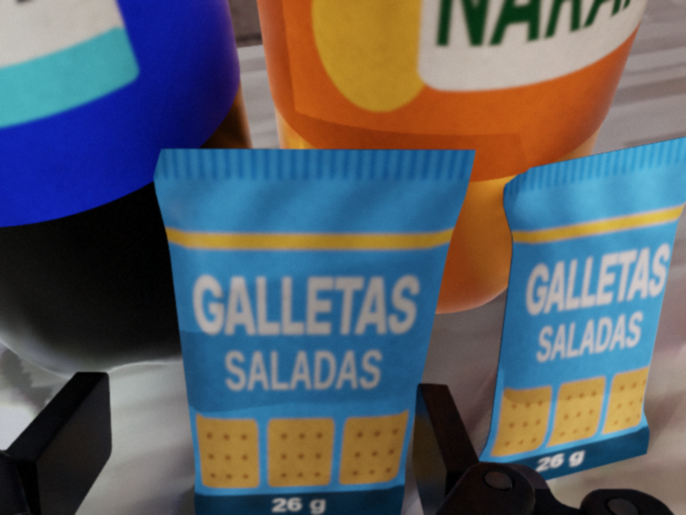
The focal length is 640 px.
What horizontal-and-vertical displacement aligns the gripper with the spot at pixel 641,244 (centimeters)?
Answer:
9.3 centimetres right, then 3.7 centimetres up
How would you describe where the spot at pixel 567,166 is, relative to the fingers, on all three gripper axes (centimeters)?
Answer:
7.6 centimetres right, then 5.6 centimetres up, then 1.5 centimetres forward
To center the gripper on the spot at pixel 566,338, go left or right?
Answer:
right
